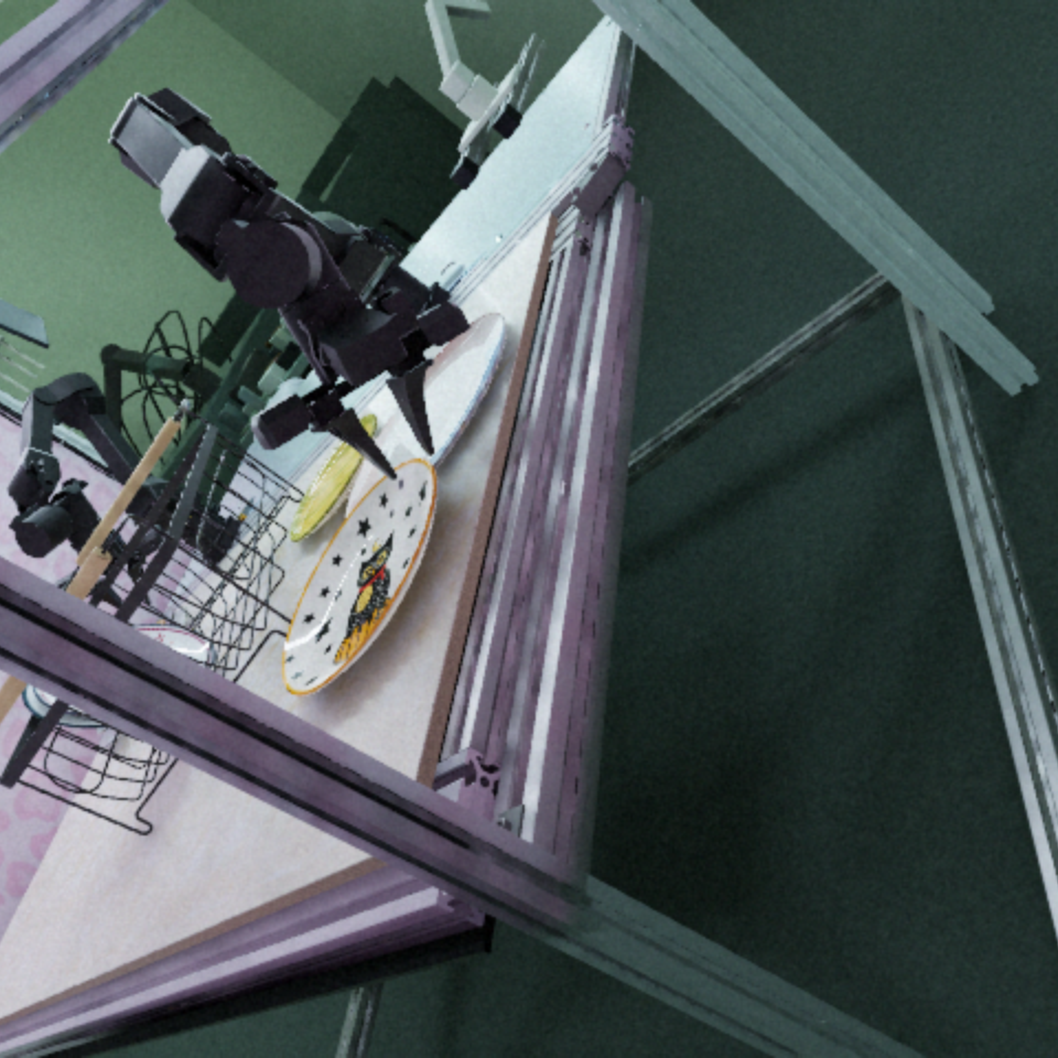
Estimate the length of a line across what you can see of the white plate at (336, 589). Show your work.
Physical size ≈ 21.4 cm
Edge pixels: (295, 693), (428, 460)
Size in the image = sqrt((428 - 295)^2 + (693 - 460)^2) = 268 px
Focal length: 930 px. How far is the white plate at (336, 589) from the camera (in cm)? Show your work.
Distance = focal length * physical size / size in the image = 930 * 21.4 / 268 = 74.3 cm
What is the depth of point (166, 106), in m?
0.836
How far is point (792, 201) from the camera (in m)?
2.264
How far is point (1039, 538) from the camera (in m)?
1.180
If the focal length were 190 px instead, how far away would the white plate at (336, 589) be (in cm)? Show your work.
Distance = focal length * physical size / size in the image = 190 * 21.4 / 268 = 15.2 cm
